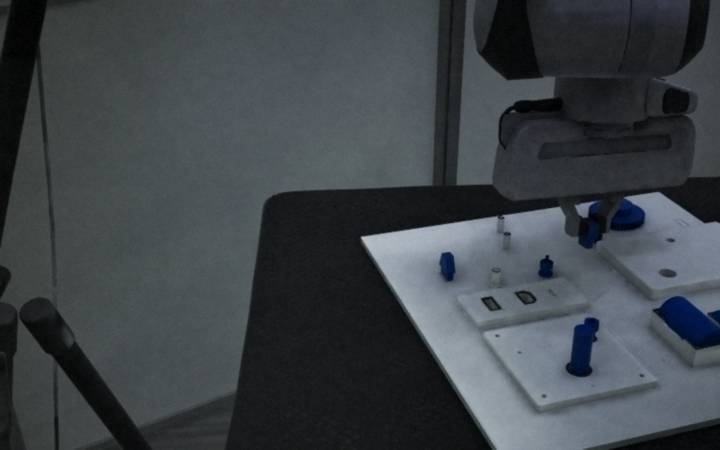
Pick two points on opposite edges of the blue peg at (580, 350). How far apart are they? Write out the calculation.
Physical span ≈ 4.4 cm
Edges: (578, 374), (584, 324)
Span in pixels = √((584 - 578)² + (374 - 324)²) = 50 px
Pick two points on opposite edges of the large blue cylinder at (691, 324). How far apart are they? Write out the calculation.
Physical span ≈ 5.9 cm
Edges: (664, 302), (714, 343)
Span in pixels = √((714 - 664)² + (343 - 302)²) = 65 px
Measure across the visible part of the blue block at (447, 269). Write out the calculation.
Physical span ≈ 2.9 cm
Edges: (446, 252), (449, 281)
Span in pixels = √((449 - 446)² + (281 - 252)²) = 29 px
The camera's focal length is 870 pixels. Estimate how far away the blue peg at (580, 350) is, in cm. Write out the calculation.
Depth = focal length × physical span / span in pixels = 870 × 4.4 / 50 = 76.6 cm
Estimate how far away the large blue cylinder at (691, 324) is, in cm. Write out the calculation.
Depth = focal length × physical span / span in pixels = 870 × 5.9 / 65 = 79.0 cm
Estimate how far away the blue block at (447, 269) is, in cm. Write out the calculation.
Depth = focal length × physical span / span in pixels = 870 × 2.9 / 29 = 87.0 cm
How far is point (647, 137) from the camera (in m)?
0.83
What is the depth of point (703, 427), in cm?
68.7
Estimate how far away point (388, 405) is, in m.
0.72
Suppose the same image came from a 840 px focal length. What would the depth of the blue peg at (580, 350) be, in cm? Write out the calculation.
Depth = focal length × physical span / span in pixels = 840 × 4.4 / 50 = 73.9 cm
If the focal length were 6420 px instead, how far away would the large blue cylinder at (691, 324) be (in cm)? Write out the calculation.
Depth = focal length × physical span / span in pixels = 6420 × 5.9 / 65 = 582.7 cm
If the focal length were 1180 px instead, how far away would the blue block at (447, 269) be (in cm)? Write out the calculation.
Depth = focal length × physical span / span in pixels = 1180 × 2.9 / 29 = 118.0 cm
